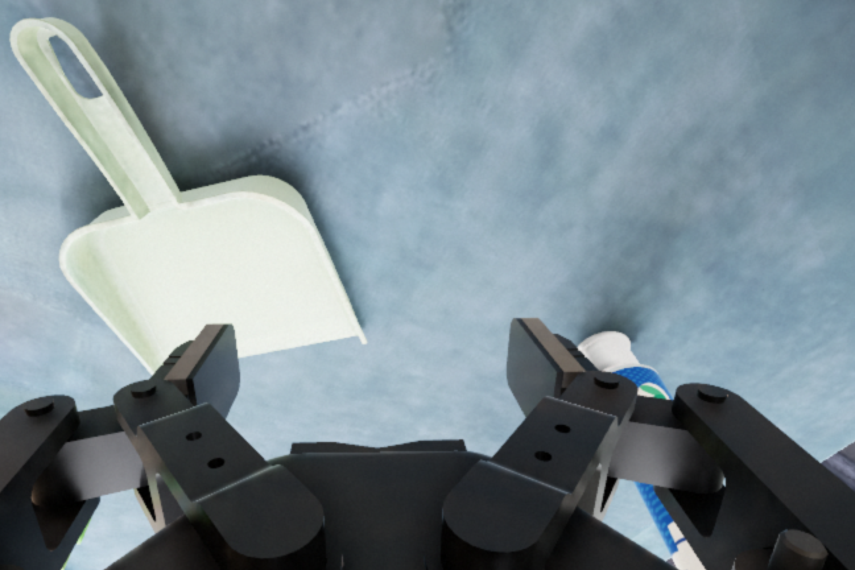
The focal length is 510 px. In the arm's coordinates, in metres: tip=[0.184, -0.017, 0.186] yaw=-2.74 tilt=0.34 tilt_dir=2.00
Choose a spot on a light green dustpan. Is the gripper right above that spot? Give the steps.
Light green dustpan: pixel (263, 276)
Spot straight below the gripper: (366, 193)
Error right in the image ≈ -0.053 m
Error up in the image ≈ -0.044 m
Image right, in the arm's axes = (cos(yaw), sin(yaw)) = (cos(-2.74), sin(-2.74)) = (-0.920, -0.391)
Image up, in the arm's axes = (-sin(yaw), cos(yaw)) = (0.391, -0.920)
Move = error right · image right + error up · image up = -0.053 · (-0.920, -0.391) + (-0.044) · (0.391, -0.920) = (0.032, 0.061) m
New position = tip + move = (0.184, -0.017) + (0.032, 0.061) = (0.216, 0.044) m
Length of the move = √(0.032² + 0.061²) = 0.069 m
Lined up (within 0.02 m)? 0.069 ≥ 0.02, so no
